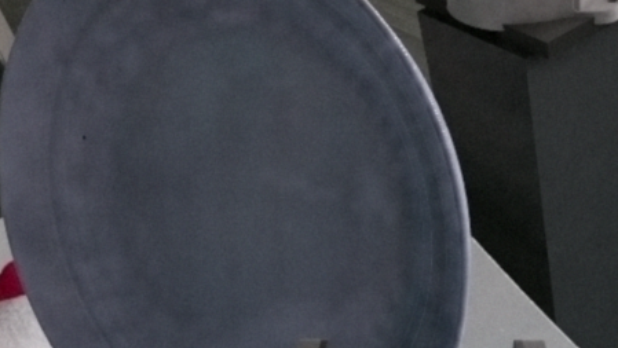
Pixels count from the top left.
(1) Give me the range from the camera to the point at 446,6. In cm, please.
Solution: 69.1 cm
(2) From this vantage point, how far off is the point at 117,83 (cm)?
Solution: 31.8 cm
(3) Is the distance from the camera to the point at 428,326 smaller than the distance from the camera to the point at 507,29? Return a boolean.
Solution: True
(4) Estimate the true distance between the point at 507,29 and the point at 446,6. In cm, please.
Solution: 7.7 cm
